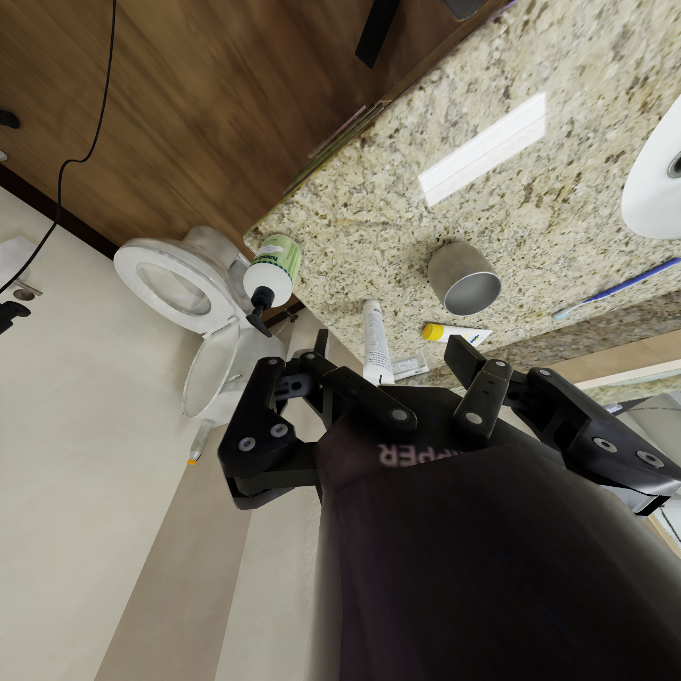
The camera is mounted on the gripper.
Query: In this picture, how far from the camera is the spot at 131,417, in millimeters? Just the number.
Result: 1019
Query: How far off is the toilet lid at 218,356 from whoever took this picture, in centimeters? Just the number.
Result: 98.2
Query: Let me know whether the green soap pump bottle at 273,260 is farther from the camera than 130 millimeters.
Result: Yes
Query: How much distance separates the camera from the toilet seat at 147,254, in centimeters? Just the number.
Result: 82.2
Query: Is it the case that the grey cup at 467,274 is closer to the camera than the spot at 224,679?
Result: Yes
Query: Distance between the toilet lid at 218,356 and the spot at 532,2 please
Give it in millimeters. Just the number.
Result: 1128
